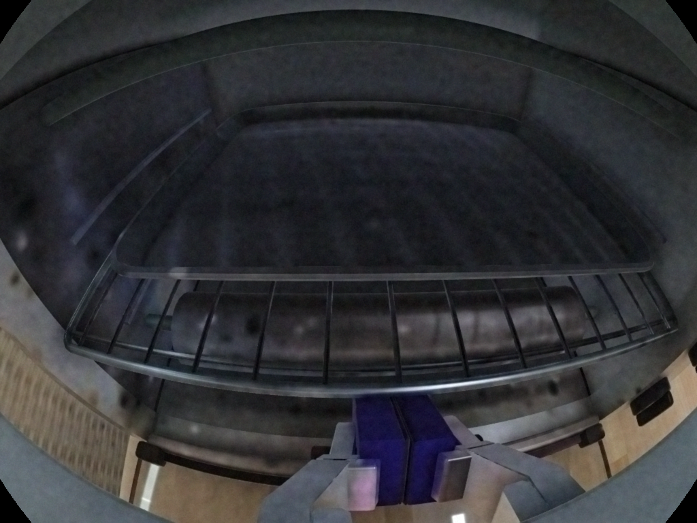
1. What depth would a depth sensor at the camera report for pixel <275, 1>?
80 mm
2. How far is the dark baking pan near <317, 209> from where the picture was taken?
119 mm
3. which one closer to camera, pixel <480, 255> or pixel <359, 345>?
pixel <480, 255>
4. How much distance separates the camera from pixel <359, 314>?
125 mm
5. Please tell me the depth of pixel <364, 178> as seen from the camera.
137 mm
6. How far is the dark baking pan near <317, 209> away from pixel <78, 139>?
121 mm
7. how far pixel <364, 178> from pixel <480, 255>
69 mm
